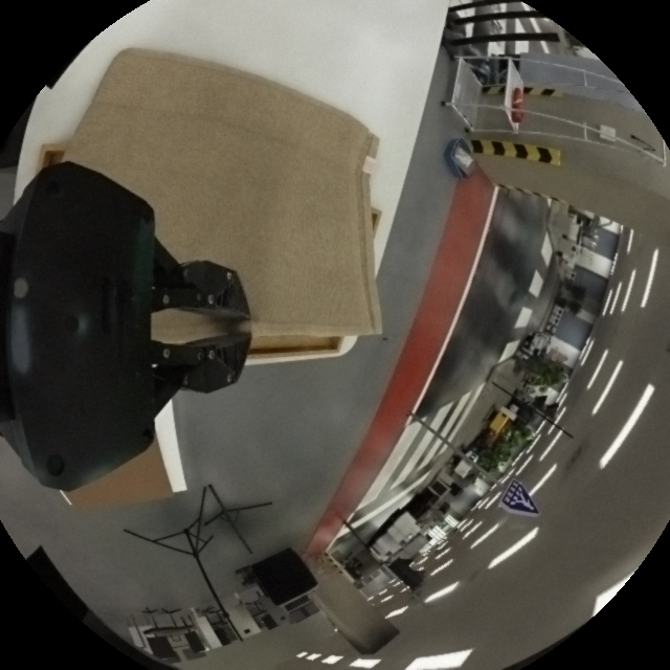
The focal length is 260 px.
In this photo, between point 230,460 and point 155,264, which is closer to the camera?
point 155,264

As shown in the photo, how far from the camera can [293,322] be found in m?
0.257

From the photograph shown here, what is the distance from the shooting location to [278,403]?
161.9 centimetres

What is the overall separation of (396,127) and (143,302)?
18.93 inches

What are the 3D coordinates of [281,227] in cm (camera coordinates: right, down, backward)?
(-5.7, -11.4, -26.1)

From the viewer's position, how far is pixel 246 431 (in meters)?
1.555

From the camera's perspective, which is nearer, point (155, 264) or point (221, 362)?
point (155, 264)

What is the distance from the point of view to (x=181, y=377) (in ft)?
0.338

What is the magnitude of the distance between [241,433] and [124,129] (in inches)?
65.76

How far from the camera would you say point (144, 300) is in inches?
2.59

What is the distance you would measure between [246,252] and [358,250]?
0.165 metres

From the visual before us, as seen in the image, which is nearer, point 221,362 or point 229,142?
point 221,362

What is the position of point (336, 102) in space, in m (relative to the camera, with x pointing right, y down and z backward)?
(0.002, -0.338, -0.278)

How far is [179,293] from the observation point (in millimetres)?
101

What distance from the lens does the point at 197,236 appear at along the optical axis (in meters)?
0.200

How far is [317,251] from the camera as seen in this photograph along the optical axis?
296 millimetres

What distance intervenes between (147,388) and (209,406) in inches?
56.72

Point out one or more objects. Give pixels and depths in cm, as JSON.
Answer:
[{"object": "rack", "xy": [505, 105], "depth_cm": 95.8}, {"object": "white box", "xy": [175, 466], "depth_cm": 120.1}, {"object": "wooden tray wall", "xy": [271, 352], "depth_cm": 39.7}]
